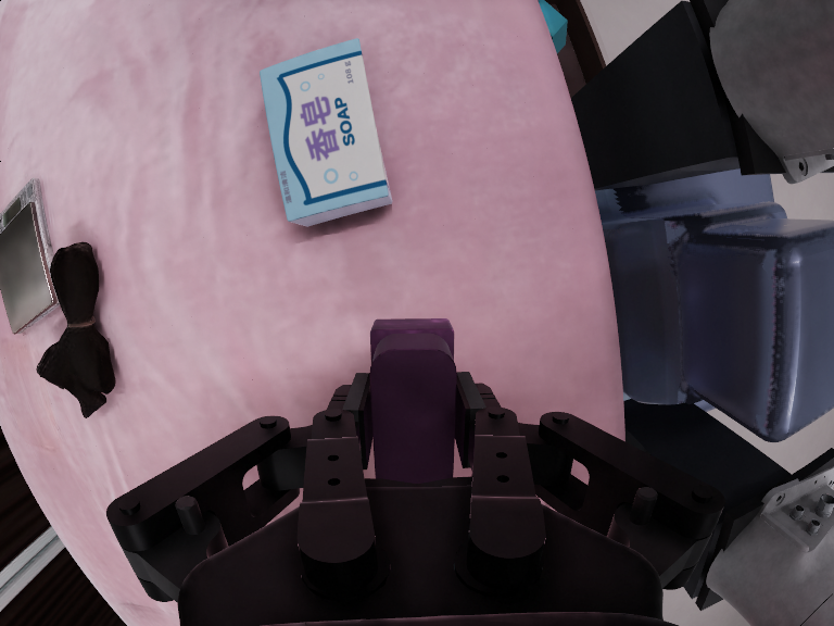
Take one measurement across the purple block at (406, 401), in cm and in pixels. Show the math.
Physical span ≈ 2.8 cm
Endpoints: (371, 401), (455, 401)
Span in the image = 455 - 371 = 84 px
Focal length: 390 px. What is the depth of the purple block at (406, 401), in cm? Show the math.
Distance = focal length · physical span / span in the image = 390 · 2.8 / 84 = 13.0 cm
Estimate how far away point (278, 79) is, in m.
0.188
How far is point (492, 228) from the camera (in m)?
0.236
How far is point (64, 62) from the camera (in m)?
0.208
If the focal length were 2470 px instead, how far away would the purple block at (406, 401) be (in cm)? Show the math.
Distance = focal length · physical span / span in the image = 2470 · 2.8 / 84 = 82.3 cm
